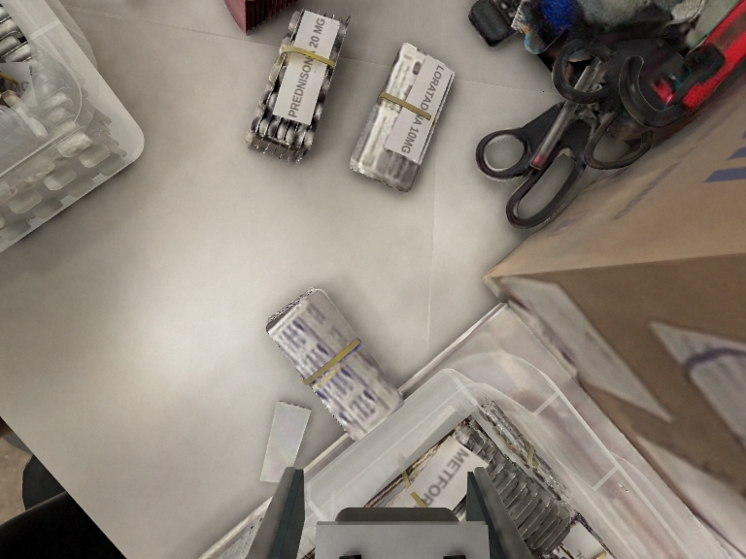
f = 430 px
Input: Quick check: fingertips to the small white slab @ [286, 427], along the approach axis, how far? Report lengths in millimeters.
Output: 132 mm
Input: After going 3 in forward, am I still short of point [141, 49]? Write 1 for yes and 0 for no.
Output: 1
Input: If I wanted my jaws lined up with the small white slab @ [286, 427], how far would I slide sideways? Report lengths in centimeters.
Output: left 6.6 cm
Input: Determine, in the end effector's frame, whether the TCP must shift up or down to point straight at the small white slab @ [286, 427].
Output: down
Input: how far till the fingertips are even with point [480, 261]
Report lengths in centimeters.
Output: 16.4 cm
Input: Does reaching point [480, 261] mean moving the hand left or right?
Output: right
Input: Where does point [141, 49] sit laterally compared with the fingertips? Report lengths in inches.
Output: left 6.5 in
